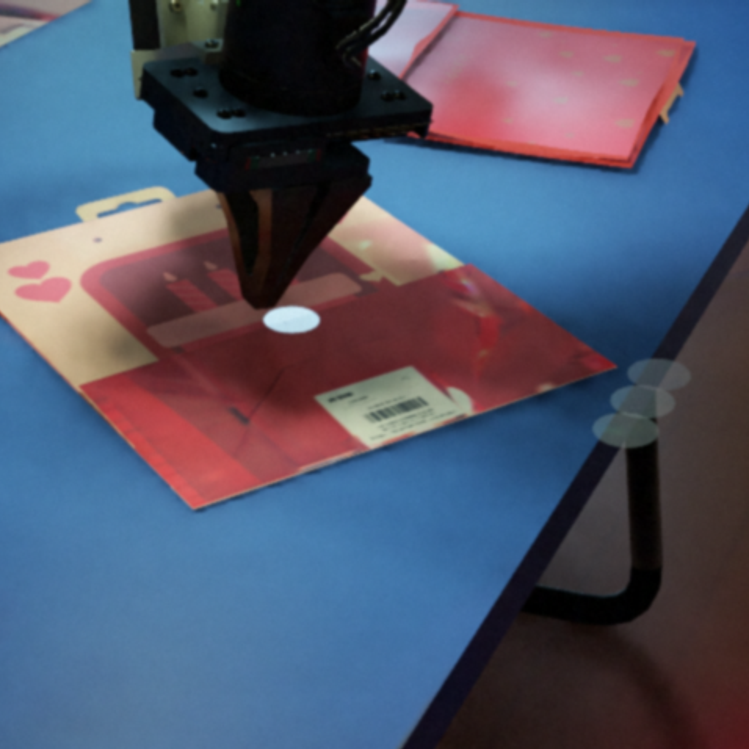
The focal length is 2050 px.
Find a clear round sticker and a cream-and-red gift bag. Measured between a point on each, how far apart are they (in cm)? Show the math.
Clear round sticker: pixel (278, 322), depth: about 86.7 cm
Cream-and-red gift bag: pixel (376, 354), depth: about 84.8 cm
Gap across the image: about 4.5 cm
Depth gap = 86.7 - 84.8 = 1.9 cm
Straight-line distance = sqrt(gap across the image^2 + depth gap^2) = sqrt(4.5^2 + 1.9^2) = 4.9 cm
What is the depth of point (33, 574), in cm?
71.9
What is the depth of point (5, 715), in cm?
65.3
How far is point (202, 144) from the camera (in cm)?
77.8
